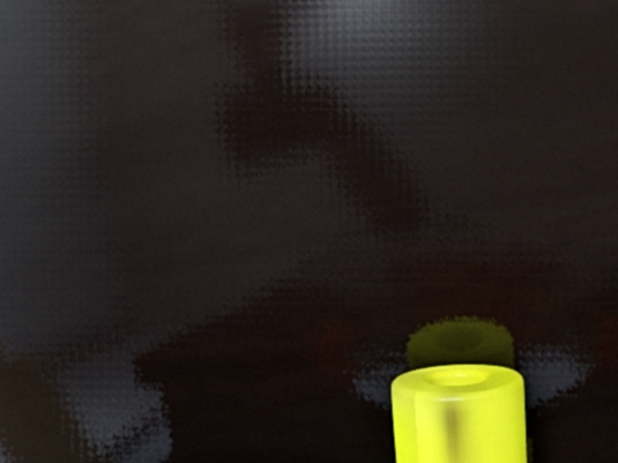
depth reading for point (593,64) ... 0.057 m
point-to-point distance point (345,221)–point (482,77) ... 0.026 m
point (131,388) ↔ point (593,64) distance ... 0.087 m
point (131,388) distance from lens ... 0.083 m
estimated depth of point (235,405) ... 0.077 m
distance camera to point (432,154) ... 0.065 m
